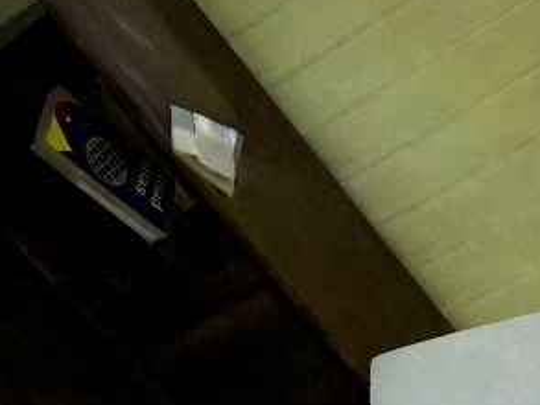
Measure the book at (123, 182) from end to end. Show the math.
Actual size ≈ 19.7 cm
Edge pixels: (40, 113), (169, 220)
Apparent size = √((169 − 40)² + (220 − 113)²) = 168 px
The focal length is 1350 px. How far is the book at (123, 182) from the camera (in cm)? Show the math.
Depth = focal length × actual size / apparent size = 1350 × 19.7 / 168 = 158.3 cm
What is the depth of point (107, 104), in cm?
167.5
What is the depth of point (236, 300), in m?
1.671
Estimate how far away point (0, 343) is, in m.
1.561
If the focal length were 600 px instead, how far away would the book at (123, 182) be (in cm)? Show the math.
Depth = focal length × actual size / apparent size = 600 × 19.7 / 168 = 70.4 cm
